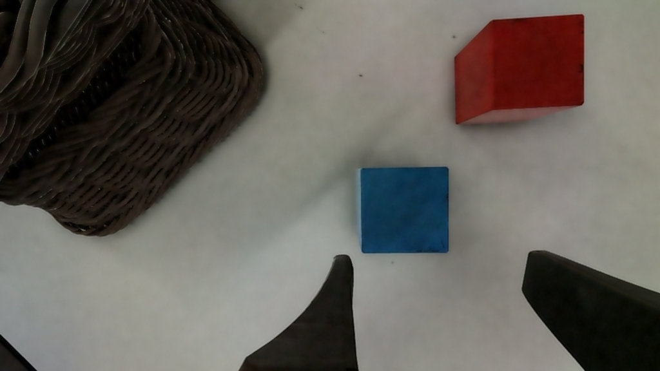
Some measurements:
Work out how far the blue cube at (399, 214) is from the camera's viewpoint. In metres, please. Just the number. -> 0.155
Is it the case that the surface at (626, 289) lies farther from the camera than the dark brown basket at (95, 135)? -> No.
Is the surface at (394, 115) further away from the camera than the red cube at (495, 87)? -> Yes.
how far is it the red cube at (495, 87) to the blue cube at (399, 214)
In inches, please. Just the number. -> 3.5
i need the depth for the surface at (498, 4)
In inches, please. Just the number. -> 7.7
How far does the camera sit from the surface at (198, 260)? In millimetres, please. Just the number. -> 213
